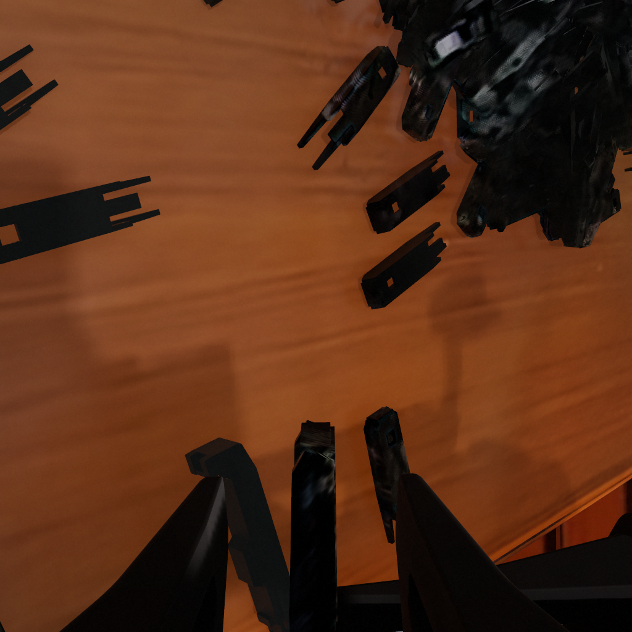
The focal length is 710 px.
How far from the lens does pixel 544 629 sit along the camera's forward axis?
0.068 m

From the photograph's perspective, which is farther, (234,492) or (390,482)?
(390,482)

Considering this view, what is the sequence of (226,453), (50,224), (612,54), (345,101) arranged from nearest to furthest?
(50,224), (226,453), (345,101), (612,54)

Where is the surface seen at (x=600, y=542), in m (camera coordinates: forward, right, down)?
(0.166, 0.067, 0.053)

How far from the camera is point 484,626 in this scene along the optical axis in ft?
0.226

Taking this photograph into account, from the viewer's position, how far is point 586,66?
0.329 metres

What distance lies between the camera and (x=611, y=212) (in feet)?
1.318

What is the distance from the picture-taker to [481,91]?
29.4cm

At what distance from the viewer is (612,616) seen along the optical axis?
6.06 inches

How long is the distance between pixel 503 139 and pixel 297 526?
0.229 metres

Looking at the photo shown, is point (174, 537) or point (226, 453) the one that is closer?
point (174, 537)

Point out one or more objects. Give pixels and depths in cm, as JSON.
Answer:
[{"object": "small black clip", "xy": [34, 219], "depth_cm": 17.9}]

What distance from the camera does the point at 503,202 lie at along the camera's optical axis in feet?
1.053

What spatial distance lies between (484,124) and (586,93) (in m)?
0.055

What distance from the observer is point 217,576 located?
0.103 m

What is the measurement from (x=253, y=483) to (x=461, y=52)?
18.6 cm

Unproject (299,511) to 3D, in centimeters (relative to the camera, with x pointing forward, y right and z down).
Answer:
(13.0, -0.3, 3.6)
